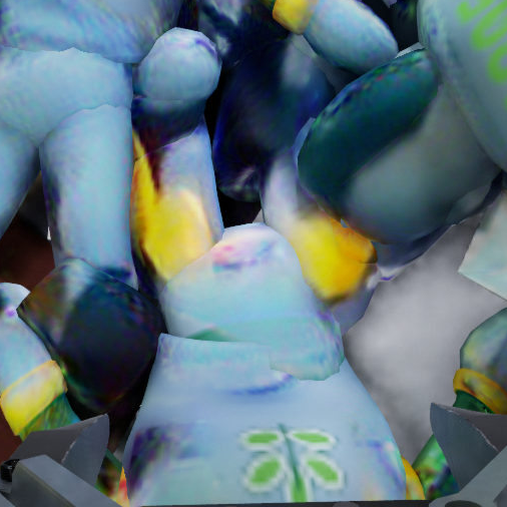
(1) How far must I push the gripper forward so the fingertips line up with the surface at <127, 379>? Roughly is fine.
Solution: Approx. 3 cm.
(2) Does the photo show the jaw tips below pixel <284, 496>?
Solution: No.
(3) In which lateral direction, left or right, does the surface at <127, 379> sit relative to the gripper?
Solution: Left, that's it.
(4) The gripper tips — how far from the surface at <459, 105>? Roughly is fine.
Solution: Close to 11 cm.
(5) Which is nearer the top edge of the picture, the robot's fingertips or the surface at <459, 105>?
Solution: The surface at <459, 105> is nearer the top of the picture than the robot's fingertips.
